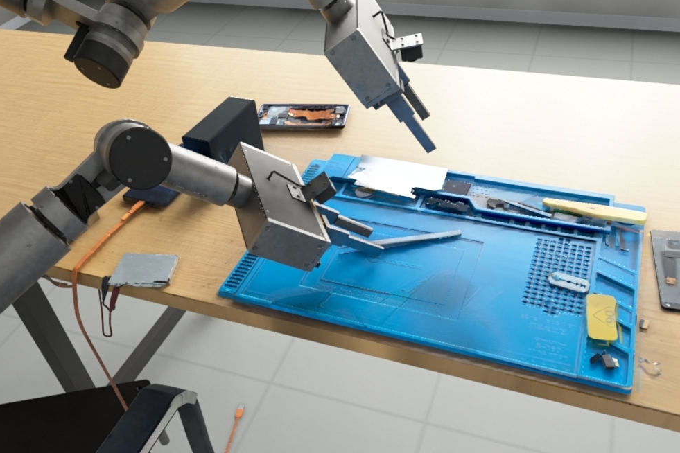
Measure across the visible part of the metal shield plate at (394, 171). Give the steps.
Physical size ≈ 12.6 cm
Edge pixels: (354, 170), (442, 185)
Size in pixels = sqrt((442 - 354)^2 + (185 - 170)^2) = 89 px
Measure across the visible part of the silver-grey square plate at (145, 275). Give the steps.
Physical size ≈ 7.8 cm
Edge pixels: (115, 269), (175, 270)
Size in pixels = sqrt((175 - 115)^2 + (270 - 269)^2) = 60 px
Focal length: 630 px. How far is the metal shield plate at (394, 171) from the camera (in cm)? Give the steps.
Depth = focal length * physical size / size in pixels = 630 * 12.6 / 89 = 89.2 cm
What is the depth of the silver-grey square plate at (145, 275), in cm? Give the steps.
Depth = focal length * physical size / size in pixels = 630 * 7.8 / 60 = 81.9 cm
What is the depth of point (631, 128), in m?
0.927
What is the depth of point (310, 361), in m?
1.621
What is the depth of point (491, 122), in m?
0.976
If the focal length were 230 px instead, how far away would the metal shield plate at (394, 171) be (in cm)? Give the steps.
Depth = focal length * physical size / size in pixels = 230 * 12.6 / 89 = 32.6 cm
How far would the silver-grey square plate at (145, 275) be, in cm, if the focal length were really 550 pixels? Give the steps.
Depth = focal length * physical size / size in pixels = 550 * 7.8 / 60 = 71.5 cm
